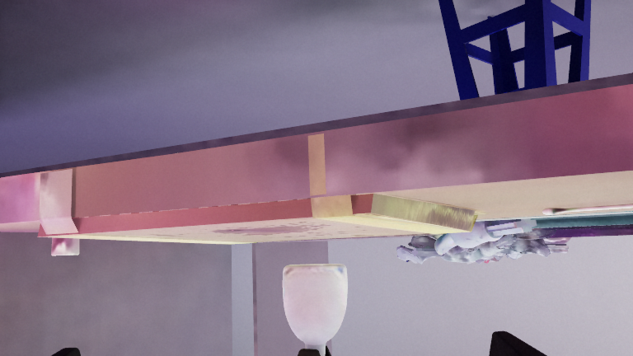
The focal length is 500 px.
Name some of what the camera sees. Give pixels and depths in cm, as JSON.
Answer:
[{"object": "white bottle", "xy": [323, 291], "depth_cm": 36.9}, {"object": "cotton swab", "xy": [556, 211], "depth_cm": 30.1}]

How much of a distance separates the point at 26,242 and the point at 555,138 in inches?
14.59

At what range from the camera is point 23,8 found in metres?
1.653

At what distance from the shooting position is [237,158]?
0.208 metres

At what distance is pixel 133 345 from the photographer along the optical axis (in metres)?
0.458

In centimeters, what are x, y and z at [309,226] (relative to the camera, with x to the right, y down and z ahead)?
(-0.3, 2.3, 23.7)

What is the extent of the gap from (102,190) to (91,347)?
0.239 meters

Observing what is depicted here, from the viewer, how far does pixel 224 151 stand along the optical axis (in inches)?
8.34

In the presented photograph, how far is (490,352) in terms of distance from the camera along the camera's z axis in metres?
0.111

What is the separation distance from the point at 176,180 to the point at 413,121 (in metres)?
0.108

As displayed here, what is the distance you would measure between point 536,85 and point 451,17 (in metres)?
0.371

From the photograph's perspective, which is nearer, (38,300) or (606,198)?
(606,198)

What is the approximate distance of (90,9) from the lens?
1.675 meters

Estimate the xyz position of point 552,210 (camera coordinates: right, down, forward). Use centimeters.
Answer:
(14.2, 2.0, 30.3)

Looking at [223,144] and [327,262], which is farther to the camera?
[327,262]

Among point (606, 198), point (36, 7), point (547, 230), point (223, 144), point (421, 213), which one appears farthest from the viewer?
point (36, 7)

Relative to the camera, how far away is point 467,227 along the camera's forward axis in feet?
0.999

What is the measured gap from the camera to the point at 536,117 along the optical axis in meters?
0.157
